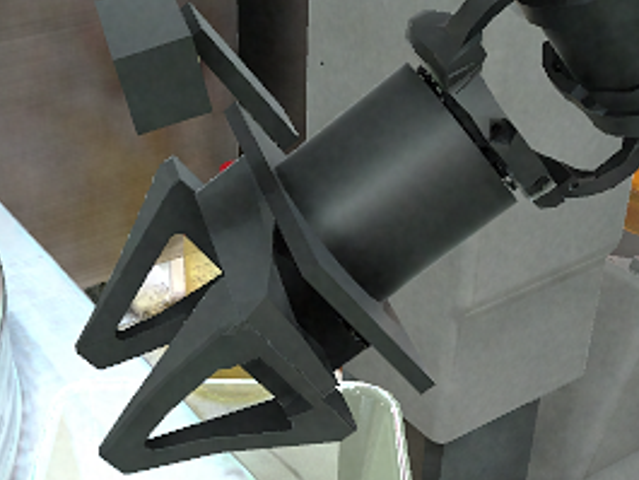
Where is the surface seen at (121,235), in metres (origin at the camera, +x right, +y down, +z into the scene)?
(-0.343, -0.009, 1.905)

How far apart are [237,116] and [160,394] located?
0.101 metres

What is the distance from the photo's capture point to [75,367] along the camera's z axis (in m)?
0.651

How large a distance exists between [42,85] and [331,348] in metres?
1.422

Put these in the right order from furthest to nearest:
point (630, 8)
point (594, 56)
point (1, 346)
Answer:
point (1, 346)
point (594, 56)
point (630, 8)

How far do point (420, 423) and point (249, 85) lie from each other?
0.549m

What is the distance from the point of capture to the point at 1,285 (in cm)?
57.9

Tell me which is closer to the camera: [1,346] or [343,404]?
[343,404]

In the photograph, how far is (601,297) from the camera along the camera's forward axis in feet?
3.412

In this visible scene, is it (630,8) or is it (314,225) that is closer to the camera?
(630,8)

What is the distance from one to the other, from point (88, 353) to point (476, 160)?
0.520ft

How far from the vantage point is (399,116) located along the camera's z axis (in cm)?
33.8

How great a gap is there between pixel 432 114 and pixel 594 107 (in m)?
0.056

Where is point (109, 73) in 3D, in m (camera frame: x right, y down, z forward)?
(-0.335, -0.266, 1.751)

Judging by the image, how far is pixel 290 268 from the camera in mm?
389

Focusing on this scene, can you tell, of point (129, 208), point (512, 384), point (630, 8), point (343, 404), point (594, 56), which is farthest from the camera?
point (129, 208)

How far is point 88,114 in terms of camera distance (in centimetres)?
176.1

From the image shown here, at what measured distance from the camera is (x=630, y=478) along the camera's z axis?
1.083 meters

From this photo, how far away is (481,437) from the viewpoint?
0.889 m

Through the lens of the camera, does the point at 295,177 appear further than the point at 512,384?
No

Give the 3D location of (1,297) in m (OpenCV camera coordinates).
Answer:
(-0.167, 0.030, 0.569)

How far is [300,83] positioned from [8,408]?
1360mm

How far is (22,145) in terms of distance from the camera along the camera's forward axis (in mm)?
1716
